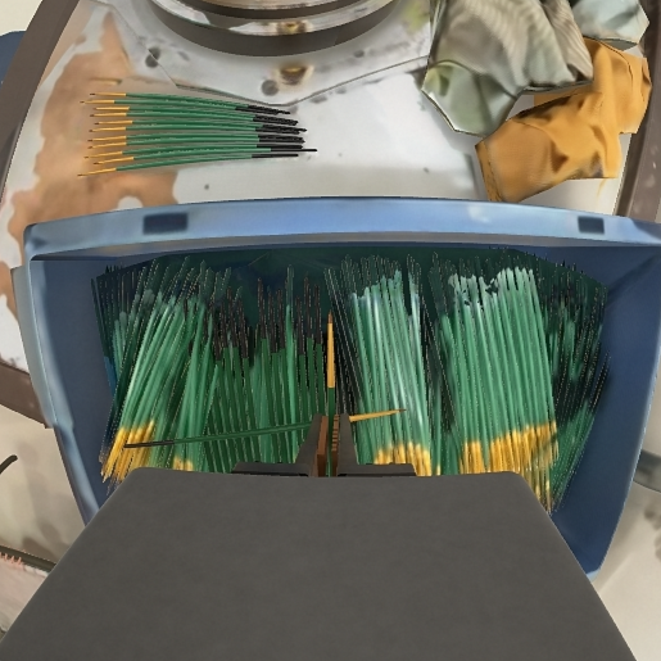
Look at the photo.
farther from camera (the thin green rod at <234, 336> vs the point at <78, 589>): the thin green rod at <234, 336>
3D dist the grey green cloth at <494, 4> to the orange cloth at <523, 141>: 121 mm
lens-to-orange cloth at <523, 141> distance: 253 mm
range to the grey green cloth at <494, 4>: 229 mm
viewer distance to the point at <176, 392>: 235 mm
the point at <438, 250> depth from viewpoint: 248 mm
